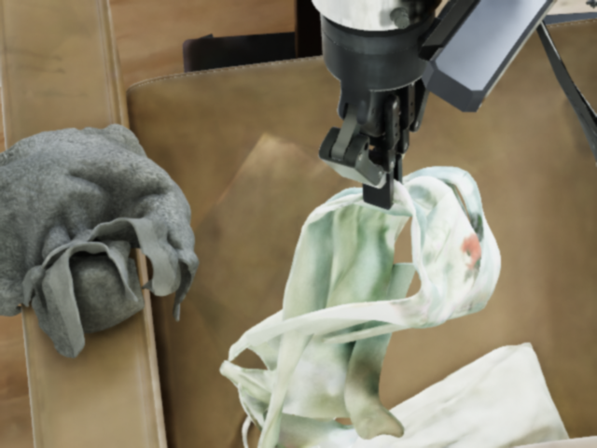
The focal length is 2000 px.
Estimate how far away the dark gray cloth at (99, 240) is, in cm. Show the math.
Actual span ~ 18.5 cm
Opposite edges: (99, 128), (99, 331)
Span in the image = 331 - 128 = 203 px
Depth = focal length * actual span / span in the image = 2000 * 18.5 / 203 = 182.3 cm
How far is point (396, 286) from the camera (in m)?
1.567
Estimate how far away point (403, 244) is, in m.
1.992
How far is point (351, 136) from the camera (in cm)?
130.9
